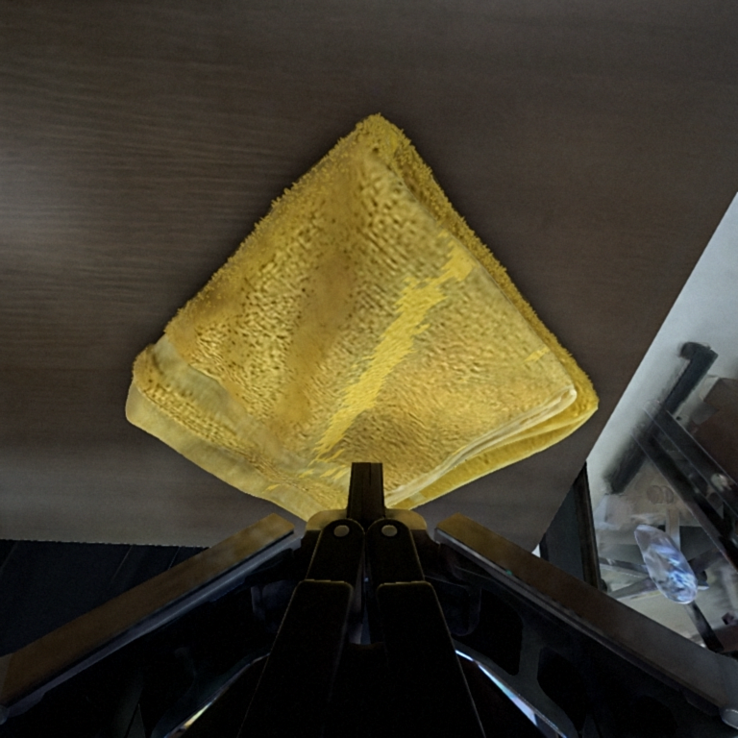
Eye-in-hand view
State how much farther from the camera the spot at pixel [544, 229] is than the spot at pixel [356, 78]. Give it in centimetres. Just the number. 2.8
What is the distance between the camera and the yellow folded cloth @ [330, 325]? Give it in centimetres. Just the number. 14.4
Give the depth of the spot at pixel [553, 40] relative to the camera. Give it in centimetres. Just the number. 12.3
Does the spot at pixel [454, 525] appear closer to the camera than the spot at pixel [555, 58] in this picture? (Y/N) Y
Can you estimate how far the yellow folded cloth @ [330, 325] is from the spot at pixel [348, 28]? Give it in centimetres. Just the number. 9.4
